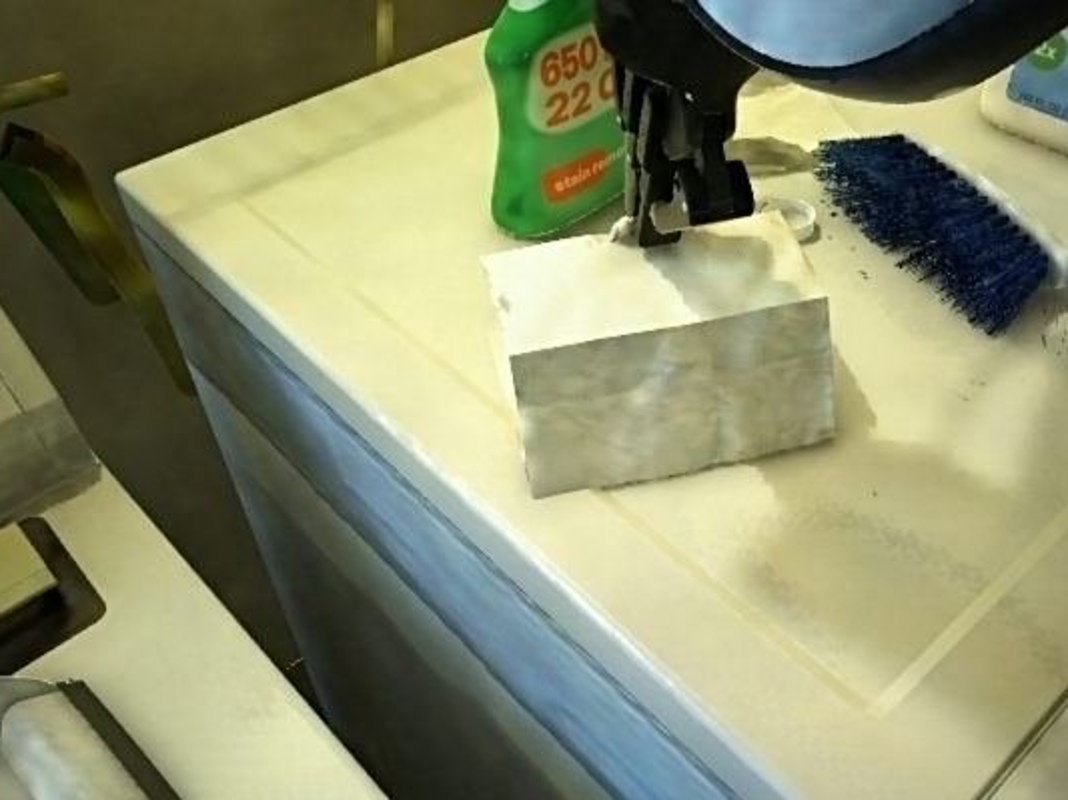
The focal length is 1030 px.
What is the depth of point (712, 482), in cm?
48.3
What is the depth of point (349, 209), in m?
0.659
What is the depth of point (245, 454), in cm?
81.1
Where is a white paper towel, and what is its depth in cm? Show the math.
Position in the image: (722, 381)
Endpoints: (501, 378), (829, 305)
Size in the image = √((829 - 501)² + (378 - 305)²) = 336 px
Real size ≈ 17.1 cm
Depth = focal length · real size / size in the image = 1030 · 17.1 / 336 = 52.4 cm
